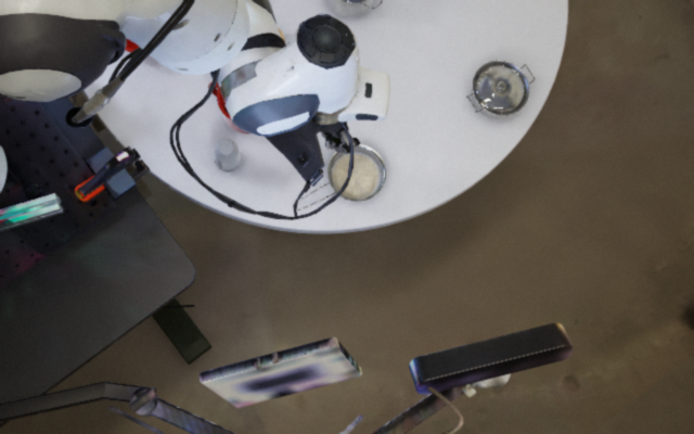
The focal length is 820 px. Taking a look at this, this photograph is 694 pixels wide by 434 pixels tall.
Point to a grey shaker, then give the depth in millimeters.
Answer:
[228, 164], 1345 millimeters

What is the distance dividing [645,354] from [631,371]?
61mm

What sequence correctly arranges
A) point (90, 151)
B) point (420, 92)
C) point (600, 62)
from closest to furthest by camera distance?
point (90, 151)
point (420, 92)
point (600, 62)

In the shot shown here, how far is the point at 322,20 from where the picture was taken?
973 mm

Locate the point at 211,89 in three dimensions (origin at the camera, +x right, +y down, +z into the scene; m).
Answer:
(-0.167, -0.157, 1.015)

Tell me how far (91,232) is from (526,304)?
1.255m

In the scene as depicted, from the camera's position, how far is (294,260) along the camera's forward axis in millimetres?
2101

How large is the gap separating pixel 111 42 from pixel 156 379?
1472 mm

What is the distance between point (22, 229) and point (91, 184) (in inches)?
4.78

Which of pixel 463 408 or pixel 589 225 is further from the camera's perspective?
pixel 589 225

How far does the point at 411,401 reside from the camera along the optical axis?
2049mm

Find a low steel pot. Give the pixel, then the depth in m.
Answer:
[496, 116], 1.427 m

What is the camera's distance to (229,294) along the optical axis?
2.067 metres

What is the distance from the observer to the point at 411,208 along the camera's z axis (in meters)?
1.397

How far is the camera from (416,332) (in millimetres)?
2088

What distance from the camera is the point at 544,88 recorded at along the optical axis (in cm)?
146.7

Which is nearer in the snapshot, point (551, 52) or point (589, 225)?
point (551, 52)

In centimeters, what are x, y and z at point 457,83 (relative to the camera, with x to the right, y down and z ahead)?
(19.5, -23.7, 145.4)

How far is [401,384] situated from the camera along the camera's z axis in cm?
205.6
